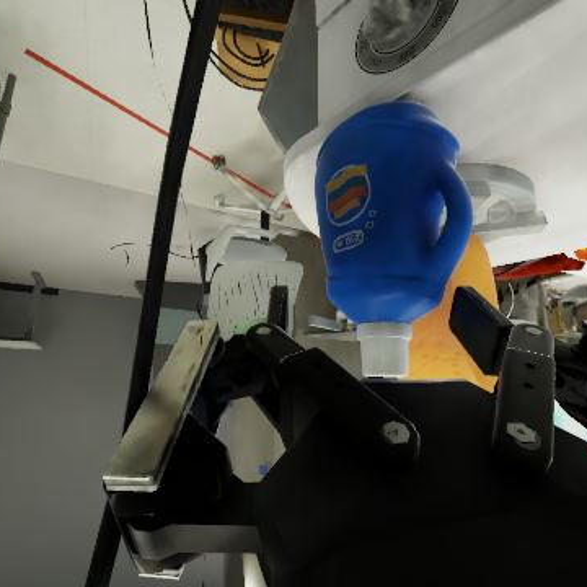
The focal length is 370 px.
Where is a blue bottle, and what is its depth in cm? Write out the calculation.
Position in the image: (375, 204)
Endpoints: (380, 102), (408, 322)
Size in pixels = √((408 − 380)² + (322 − 102)²) = 222 px
Physical size ≈ 9.9 cm
Depth = focal length × physical size / size in pixels = 370 × 9.9 / 222 = 16.5 cm
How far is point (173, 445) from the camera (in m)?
0.077
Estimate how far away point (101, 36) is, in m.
1.143
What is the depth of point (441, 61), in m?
0.158
